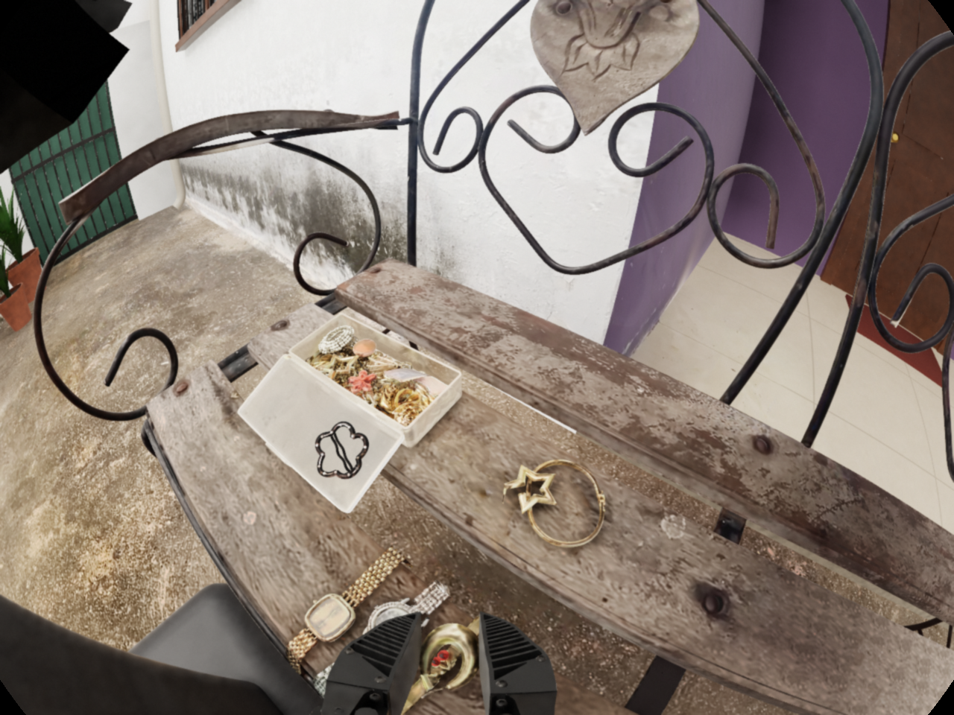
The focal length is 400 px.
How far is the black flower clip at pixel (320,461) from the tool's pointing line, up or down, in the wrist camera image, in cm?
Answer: up 6.8 centimetres
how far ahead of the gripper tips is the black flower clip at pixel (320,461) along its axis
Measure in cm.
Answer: about 11.1 centimetres
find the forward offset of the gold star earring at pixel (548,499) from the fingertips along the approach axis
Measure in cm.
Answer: about 9.6 centimetres
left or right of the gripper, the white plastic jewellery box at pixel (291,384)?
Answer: left
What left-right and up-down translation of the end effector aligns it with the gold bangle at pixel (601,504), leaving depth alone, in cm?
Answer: right 10.0 centimetres and up 4.0 centimetres
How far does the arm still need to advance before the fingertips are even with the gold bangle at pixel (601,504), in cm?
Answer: about 9.7 centimetres
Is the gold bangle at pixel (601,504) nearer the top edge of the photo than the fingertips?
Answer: yes
